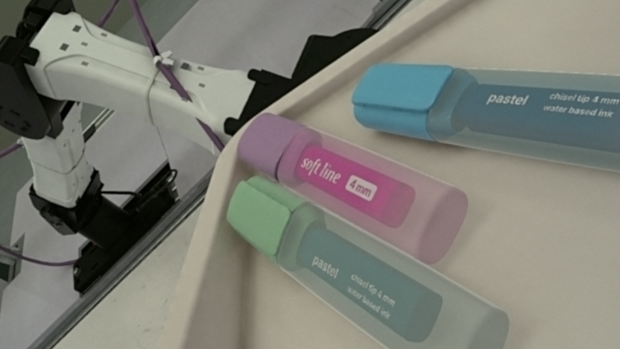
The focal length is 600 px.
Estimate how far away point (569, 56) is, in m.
0.185
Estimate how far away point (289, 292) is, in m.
0.206
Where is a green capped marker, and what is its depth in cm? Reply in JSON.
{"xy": [474, 333], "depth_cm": 13.4}
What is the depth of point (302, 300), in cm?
20.0
